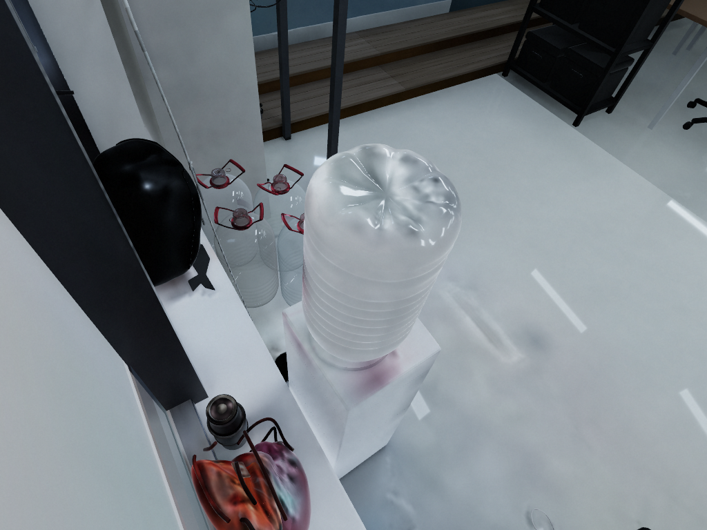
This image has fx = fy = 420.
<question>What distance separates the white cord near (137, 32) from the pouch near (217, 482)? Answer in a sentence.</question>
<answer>My estimate is 1.27m.</answer>
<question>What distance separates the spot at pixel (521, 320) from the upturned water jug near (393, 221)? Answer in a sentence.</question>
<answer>My estimate is 1.73m.</answer>
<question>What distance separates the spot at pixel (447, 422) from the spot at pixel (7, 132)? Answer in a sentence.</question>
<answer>My estimate is 1.71m.</answer>
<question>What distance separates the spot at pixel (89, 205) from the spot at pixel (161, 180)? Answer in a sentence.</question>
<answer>My estimate is 0.75m.</answer>
